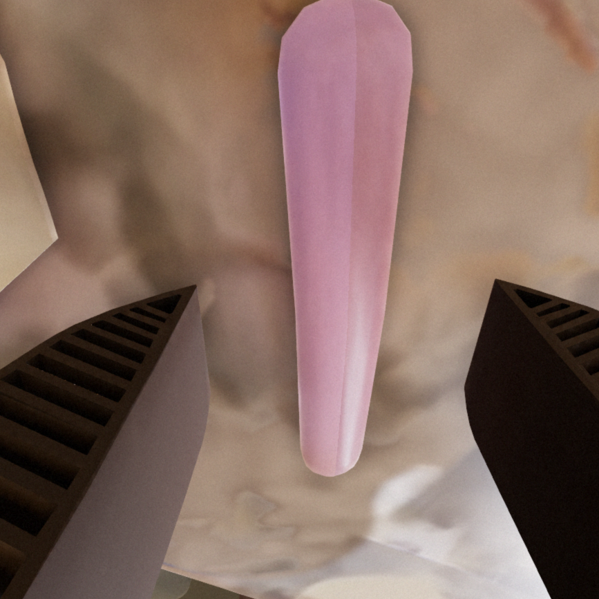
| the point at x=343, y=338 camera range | 3.0 inches |
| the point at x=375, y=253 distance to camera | 2.7 inches |
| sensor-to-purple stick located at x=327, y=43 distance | 2.1 inches |
